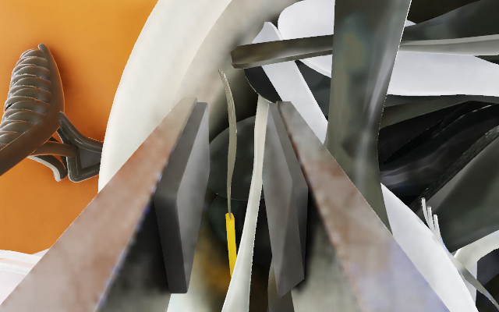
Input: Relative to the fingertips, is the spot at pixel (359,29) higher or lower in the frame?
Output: Higher.
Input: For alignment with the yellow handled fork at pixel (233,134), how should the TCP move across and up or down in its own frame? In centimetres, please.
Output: left 0.2; down 1.3
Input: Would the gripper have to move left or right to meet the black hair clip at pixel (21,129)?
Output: left
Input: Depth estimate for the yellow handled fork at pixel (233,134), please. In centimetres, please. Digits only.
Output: 10.9
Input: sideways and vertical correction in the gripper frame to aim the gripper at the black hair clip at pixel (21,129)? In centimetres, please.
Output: left 10.3; down 1.6
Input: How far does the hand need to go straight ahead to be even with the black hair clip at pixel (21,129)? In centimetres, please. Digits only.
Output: 4.7
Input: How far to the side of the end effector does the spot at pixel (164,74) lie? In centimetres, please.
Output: left 2.1
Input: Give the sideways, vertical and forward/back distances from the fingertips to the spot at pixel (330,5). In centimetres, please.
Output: right 4.5; up 3.5; forward 7.1
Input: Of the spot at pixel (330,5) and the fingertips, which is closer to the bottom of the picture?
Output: The fingertips.
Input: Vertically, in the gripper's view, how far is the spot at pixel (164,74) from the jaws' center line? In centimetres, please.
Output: up 1.7
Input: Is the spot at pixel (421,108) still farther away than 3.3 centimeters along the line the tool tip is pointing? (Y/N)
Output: Y.
